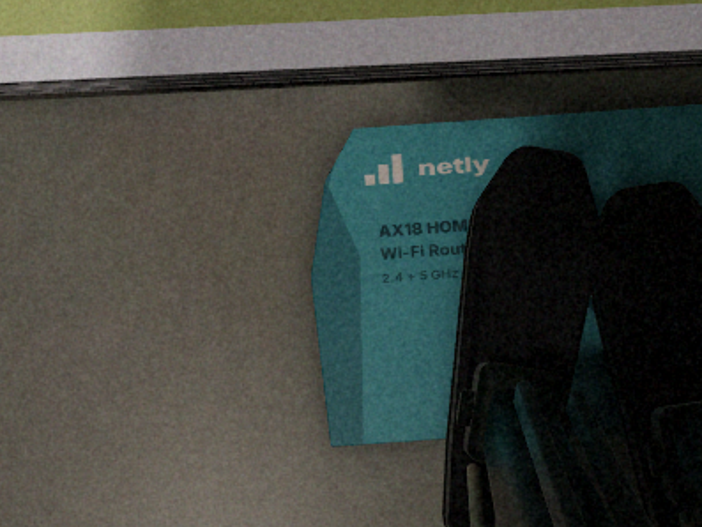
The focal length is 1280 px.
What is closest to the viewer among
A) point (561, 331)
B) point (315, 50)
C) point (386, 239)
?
point (315, 50)

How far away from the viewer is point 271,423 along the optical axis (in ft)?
2.898

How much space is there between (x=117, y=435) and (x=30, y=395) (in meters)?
0.067

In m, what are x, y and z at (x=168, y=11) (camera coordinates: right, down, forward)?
(-0.021, -0.029, 0.147)

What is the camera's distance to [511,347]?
807 mm

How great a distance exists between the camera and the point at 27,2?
0.147 metres

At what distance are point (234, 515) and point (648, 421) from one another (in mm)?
287

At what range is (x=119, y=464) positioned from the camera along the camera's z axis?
883mm

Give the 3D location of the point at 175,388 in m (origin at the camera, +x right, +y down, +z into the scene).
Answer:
(-0.121, 0.086, 0.887)

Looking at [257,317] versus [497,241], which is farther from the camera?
[257,317]

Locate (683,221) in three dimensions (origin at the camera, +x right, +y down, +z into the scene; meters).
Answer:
(0.215, -0.027, 0.825)

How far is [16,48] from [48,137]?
785 mm

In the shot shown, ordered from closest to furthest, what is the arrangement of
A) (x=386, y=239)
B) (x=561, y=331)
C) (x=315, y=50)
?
(x=315, y=50)
(x=561, y=331)
(x=386, y=239)

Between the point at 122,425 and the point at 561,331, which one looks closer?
the point at 561,331

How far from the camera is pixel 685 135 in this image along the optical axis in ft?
2.861

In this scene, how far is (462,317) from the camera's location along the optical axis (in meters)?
0.819

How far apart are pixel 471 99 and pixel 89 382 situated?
0.332m

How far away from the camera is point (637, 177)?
2.852 ft

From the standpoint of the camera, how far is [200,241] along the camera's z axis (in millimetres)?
898

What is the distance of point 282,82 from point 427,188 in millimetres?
721

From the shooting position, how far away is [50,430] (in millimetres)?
886

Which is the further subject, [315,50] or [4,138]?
[4,138]

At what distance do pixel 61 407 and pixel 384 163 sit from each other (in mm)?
280
